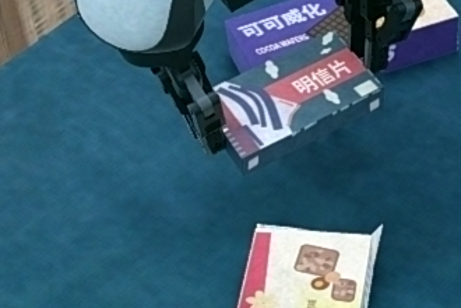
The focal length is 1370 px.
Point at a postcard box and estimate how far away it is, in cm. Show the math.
Pixel: (322, 90)
Endpoints: (224, 133), (362, 65)
Apparent size = sqrt((362 - 224)^2 + (133 - 65)^2) = 154 px
Real size ≈ 14.2 cm
Distance from the camera = focal length * real size / apparent size = 1370 * 14.2 / 154 = 126.3 cm
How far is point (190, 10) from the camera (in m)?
0.910
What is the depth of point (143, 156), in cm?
133.8
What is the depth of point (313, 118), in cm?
120.2
